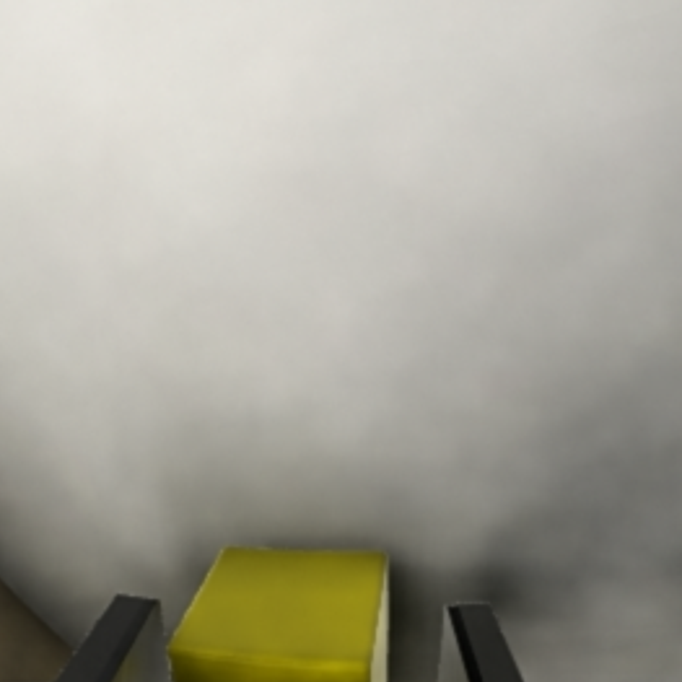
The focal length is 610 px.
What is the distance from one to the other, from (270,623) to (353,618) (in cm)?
1.2

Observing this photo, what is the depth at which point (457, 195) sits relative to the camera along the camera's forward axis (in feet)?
0.291

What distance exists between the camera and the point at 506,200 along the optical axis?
8.8cm

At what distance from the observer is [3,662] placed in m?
0.103

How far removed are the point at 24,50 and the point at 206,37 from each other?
0.114 feet

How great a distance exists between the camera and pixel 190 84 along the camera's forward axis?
87mm

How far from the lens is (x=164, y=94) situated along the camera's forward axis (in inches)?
3.46

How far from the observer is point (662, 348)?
3.64 inches

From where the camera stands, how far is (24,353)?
10.2 centimetres

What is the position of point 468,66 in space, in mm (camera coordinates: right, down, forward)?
(19, -41, 83)

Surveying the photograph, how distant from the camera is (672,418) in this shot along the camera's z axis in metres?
0.096

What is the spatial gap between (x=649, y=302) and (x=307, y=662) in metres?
0.075

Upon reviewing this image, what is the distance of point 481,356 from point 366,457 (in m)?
0.025

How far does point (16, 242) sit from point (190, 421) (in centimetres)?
4.4

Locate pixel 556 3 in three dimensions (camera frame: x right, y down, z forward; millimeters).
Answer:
(34, -51, 79)

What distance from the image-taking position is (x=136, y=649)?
0.077 m

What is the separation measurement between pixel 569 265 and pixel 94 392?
0.083 meters

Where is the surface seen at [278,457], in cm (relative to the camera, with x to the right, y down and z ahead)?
(-1.0, 2.0, 10.3)
